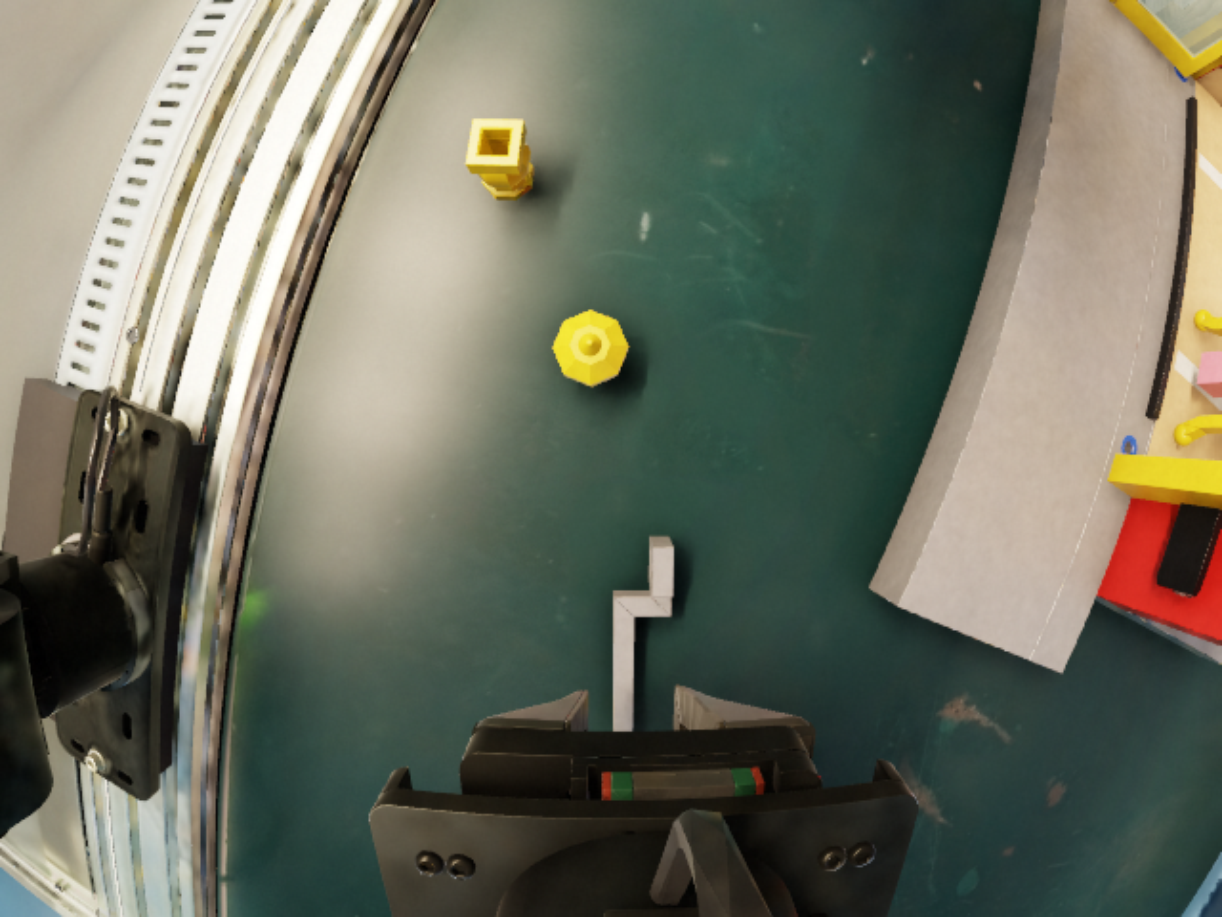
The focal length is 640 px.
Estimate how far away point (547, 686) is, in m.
0.252
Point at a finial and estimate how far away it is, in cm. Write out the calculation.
Location: (602, 339)
Endpoints: (577, 381), (603, 315)
Size in pixels = √((603 − 577)² + (381 − 315)²) = 71 px
Physical size ≈ 2.6 cm
Depth = focal length × physical size ÷ size in pixels = 640 × 2.6 ÷ 71 = 23.4 cm
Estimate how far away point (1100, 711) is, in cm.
25.5
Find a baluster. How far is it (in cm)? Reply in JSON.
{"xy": [499, 170], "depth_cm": 21.1}
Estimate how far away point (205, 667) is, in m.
0.260
